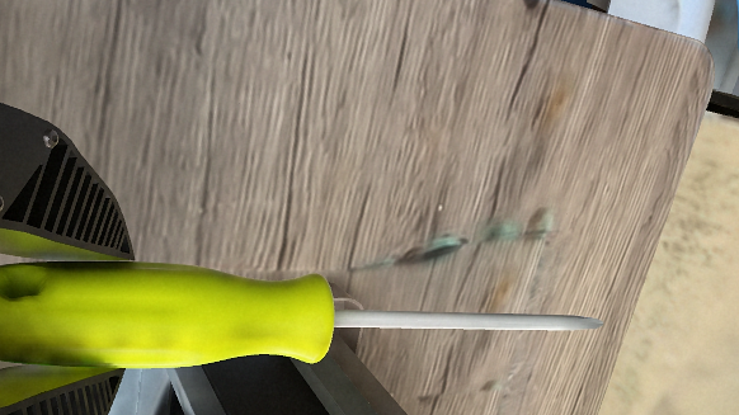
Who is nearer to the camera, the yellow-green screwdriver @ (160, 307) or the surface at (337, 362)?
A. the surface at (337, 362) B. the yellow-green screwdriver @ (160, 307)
B
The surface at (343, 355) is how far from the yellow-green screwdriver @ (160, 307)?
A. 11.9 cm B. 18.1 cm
B
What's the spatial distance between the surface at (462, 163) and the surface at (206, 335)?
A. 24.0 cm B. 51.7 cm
A
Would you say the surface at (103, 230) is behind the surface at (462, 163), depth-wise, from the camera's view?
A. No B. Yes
A
